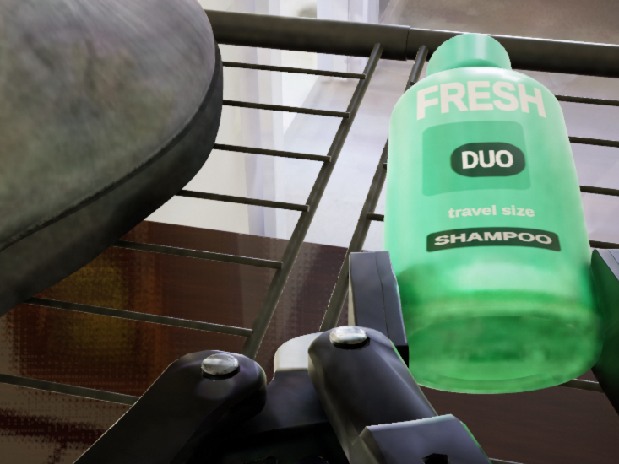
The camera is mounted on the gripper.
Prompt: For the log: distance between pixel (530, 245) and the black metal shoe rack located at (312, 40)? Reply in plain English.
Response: The estimated distance from the black metal shoe rack located at (312, 40) to pixel (530, 245) is 0.248 m.

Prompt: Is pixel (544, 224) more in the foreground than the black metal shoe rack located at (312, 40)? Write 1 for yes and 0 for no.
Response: 1

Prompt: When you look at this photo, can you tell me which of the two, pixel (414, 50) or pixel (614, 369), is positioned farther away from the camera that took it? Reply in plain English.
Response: In terms of distance to the camera, between pixel (414, 50) and pixel (614, 369) the larger belongs to pixel (414, 50).

